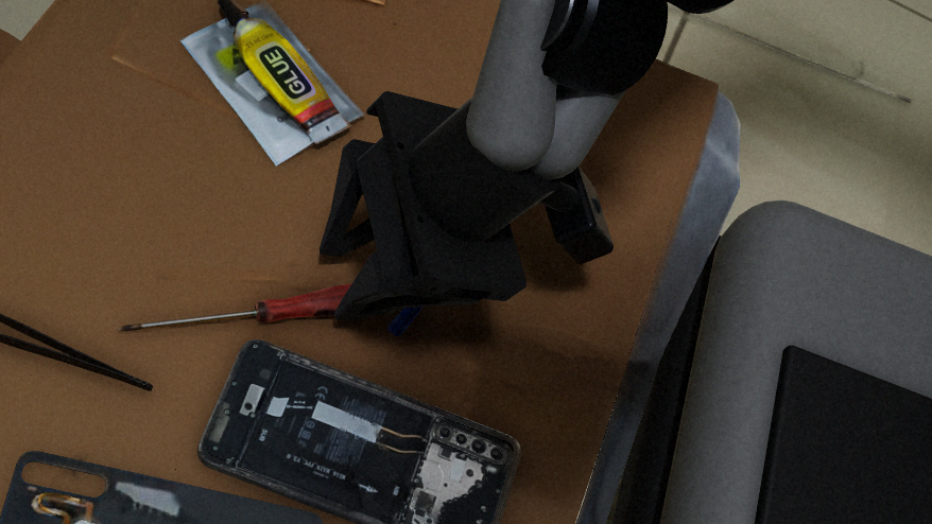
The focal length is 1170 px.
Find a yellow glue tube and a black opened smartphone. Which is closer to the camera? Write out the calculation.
Yellow glue tube: at (321, 122), depth ~ 68.4 cm
Black opened smartphone: at (256, 440), depth ~ 60.0 cm
Compare the depths: 60.0 < 68.4
Closer: black opened smartphone
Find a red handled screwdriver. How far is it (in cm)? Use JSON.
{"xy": [297, 307], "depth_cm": 63.1}
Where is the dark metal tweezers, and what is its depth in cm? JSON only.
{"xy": [91, 362], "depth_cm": 60.1}
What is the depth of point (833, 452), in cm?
74.3
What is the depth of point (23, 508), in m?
0.567
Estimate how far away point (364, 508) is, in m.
0.599
